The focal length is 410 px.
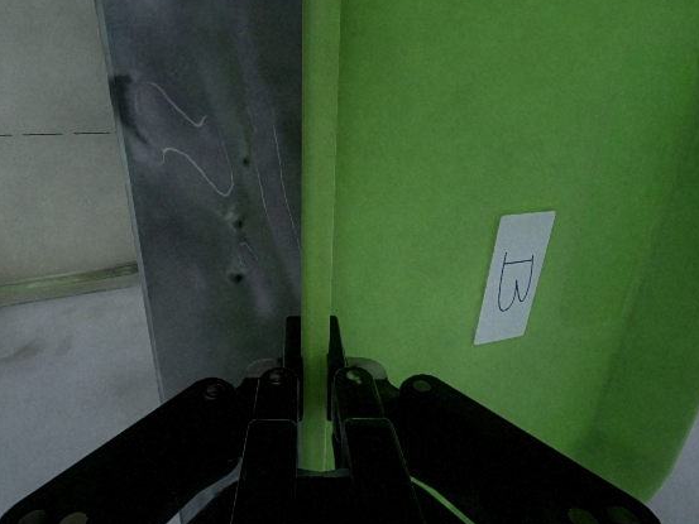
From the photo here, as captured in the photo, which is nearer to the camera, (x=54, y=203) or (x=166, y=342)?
(x=166, y=342)

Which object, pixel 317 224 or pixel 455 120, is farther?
pixel 455 120

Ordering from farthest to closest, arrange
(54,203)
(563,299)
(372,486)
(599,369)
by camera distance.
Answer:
1. (54,203)
2. (599,369)
3. (563,299)
4. (372,486)

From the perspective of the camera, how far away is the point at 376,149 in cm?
16.9

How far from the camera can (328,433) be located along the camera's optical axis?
0.211 metres

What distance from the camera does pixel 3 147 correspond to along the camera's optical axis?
2.236 ft

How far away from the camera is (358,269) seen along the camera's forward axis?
0.185m

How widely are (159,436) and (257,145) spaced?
0.150 meters

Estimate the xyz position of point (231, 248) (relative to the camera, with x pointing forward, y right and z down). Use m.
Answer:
(0.214, -0.064, -0.007)

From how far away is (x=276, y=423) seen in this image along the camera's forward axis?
3.76 inches

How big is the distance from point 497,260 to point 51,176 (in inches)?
33.37

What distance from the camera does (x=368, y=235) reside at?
18.1cm

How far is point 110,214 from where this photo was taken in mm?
805

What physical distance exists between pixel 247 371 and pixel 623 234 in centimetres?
24.2

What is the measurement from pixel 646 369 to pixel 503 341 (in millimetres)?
123

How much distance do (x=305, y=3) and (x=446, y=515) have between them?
11.7 centimetres

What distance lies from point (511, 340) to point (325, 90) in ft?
0.653

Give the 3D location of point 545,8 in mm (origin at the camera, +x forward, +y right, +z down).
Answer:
(184, 80, -106)

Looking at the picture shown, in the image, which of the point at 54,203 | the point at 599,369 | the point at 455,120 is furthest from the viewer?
the point at 54,203

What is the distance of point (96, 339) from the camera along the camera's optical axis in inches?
23.43

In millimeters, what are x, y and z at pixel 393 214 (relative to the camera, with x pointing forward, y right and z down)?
(184, 18, -21)

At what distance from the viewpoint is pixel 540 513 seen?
0.085m

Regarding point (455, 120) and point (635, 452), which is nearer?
point (455, 120)
